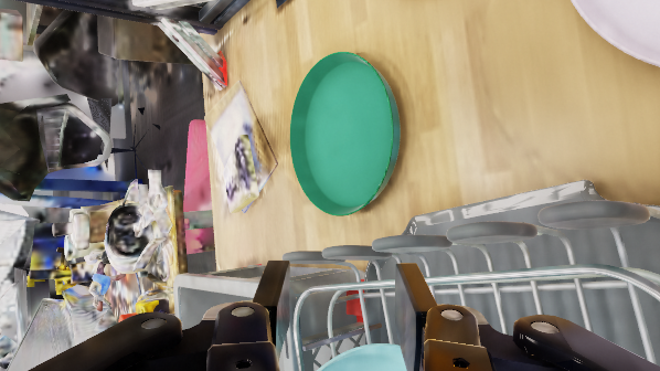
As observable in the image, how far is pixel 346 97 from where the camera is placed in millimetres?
547

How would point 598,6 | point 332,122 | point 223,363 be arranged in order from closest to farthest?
1. point 223,363
2. point 598,6
3. point 332,122

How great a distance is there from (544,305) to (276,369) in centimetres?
32.1

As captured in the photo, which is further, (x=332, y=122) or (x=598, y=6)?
(x=332, y=122)

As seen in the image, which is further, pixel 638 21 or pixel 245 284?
pixel 245 284

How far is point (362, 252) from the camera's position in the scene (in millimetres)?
358

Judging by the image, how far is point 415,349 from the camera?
0.392ft

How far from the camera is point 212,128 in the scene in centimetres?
83.1

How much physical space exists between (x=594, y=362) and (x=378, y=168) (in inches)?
16.71

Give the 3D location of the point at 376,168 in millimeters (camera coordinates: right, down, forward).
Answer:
(50, -19, 512)

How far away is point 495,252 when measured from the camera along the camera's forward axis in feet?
1.25

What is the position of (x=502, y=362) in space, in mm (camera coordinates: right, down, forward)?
(36, 37, 102)

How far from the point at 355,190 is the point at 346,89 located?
0.12 metres

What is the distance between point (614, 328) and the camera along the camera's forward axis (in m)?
0.31

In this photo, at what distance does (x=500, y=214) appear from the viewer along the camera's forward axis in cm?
37.8

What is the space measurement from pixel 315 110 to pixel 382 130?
124 mm

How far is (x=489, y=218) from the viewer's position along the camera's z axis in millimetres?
386
